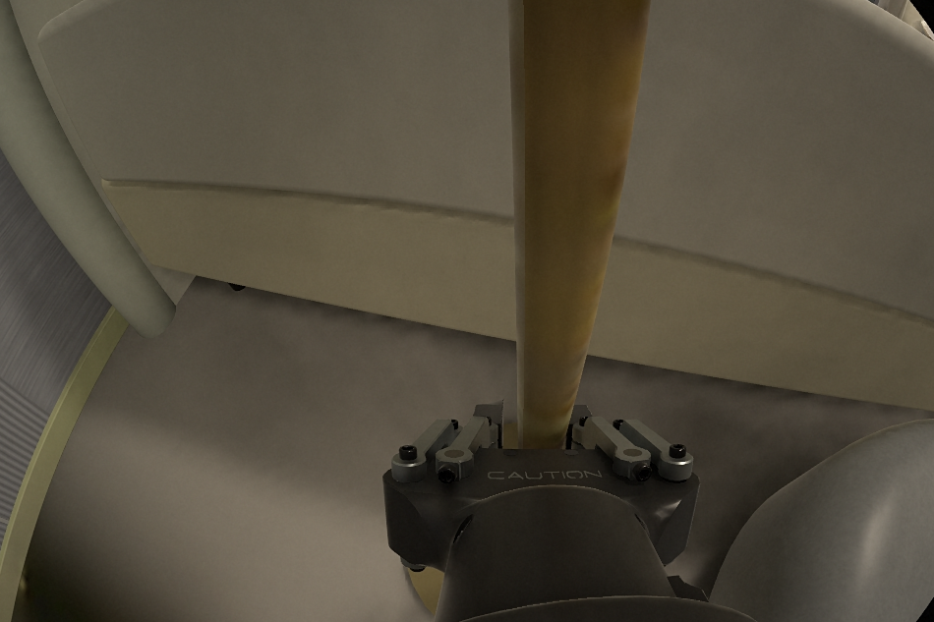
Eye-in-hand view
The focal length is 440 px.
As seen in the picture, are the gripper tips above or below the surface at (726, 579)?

above

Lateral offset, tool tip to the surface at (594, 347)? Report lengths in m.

right by 0.082 m

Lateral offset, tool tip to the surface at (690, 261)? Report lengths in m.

right by 0.143 m

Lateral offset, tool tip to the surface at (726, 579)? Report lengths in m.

right by 0.206 m

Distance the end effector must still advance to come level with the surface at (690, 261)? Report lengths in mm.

approx. 121 mm

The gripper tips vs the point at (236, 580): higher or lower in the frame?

higher

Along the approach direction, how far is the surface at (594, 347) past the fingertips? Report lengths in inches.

approx. 9.4 in

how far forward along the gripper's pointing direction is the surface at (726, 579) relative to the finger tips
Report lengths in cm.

approx. 9.0 cm

